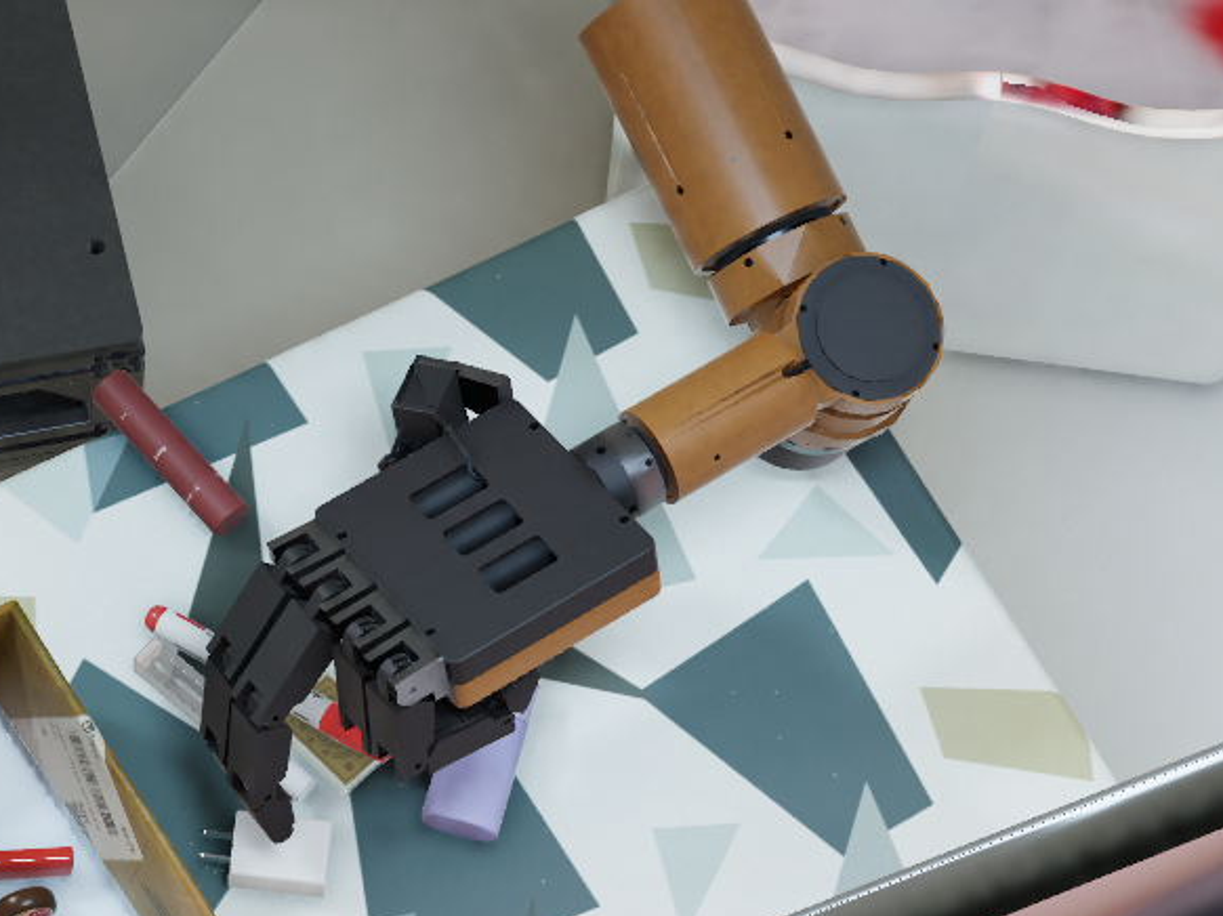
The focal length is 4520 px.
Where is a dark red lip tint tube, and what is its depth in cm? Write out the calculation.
Pixel: (160, 427)
Opposite edges: (103, 379), (195, 480)
Size in the image = sqrt((195 - 103)**2 + (480 - 379)**2) = 137 px
Physical size ~ 7.3 cm
Depth = focal length * physical size / size in the image = 4520 * 7.3 / 137 = 240.8 cm
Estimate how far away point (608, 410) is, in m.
2.370
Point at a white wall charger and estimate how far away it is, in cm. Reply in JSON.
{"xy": [284, 872], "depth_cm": 223.6}
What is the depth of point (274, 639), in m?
2.136
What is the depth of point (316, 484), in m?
2.337
